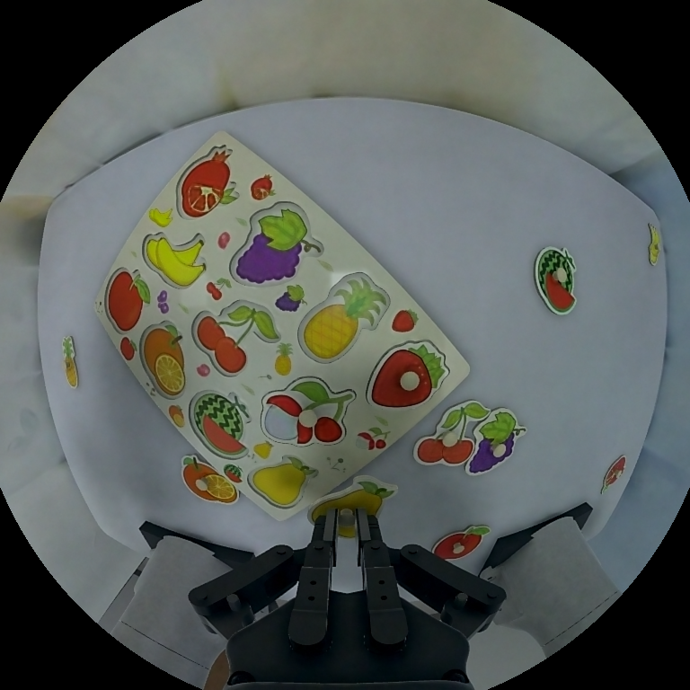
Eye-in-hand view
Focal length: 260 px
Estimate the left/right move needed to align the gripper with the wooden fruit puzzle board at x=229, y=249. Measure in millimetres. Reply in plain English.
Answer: The side-to-side move that centers the gripper on the wooden fruit puzzle board at x=229, y=249 is 86 millimetres left.
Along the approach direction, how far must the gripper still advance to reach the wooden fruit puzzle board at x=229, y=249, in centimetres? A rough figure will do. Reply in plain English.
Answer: The approach-axis offset between the TCP and the wooden fruit puzzle board at x=229, y=249 is 2 centimetres.
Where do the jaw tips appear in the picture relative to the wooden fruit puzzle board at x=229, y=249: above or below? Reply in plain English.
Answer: In the picture, the jaw tips are below the wooden fruit puzzle board at x=229, y=249.
